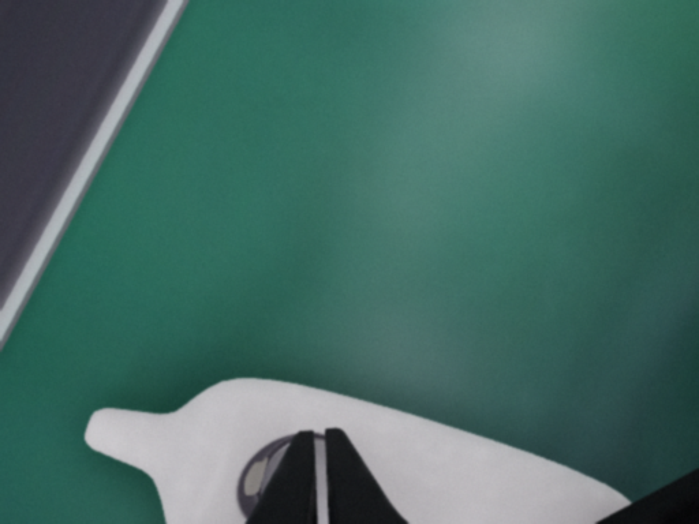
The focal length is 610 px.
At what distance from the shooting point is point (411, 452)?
0.120m

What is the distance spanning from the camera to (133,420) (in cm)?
12.0

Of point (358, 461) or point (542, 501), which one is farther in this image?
point (542, 501)

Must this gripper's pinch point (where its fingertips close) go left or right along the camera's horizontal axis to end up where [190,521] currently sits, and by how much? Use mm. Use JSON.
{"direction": "left", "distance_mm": 24}

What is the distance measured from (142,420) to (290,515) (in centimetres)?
5.4

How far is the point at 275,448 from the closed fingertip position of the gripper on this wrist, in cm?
1.3

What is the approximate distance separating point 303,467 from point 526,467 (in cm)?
5.1

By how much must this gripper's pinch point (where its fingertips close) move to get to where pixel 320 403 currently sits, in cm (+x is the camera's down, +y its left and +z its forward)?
(-0.8, 0.1, 0.9)

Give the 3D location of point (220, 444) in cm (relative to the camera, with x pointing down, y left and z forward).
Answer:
(3.4, 2.4, 11.3)

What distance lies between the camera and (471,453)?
0.393ft

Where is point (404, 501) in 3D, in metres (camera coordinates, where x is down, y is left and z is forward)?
(0.046, -0.011, 0.118)

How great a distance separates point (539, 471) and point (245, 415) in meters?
0.059

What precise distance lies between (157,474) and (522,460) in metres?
0.071

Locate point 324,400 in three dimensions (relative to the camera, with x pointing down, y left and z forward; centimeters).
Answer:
(2.8, 0.5, 12.3)

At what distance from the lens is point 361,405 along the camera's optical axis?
125 millimetres

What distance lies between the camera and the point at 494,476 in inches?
4.63

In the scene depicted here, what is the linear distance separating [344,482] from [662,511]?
0.193 ft

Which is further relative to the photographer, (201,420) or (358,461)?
(201,420)

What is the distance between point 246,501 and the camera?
117 millimetres

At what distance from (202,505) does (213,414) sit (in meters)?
0.016

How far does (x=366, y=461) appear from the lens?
0.119 metres

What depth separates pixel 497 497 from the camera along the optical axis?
0.116 meters

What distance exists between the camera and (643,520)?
10.6 cm
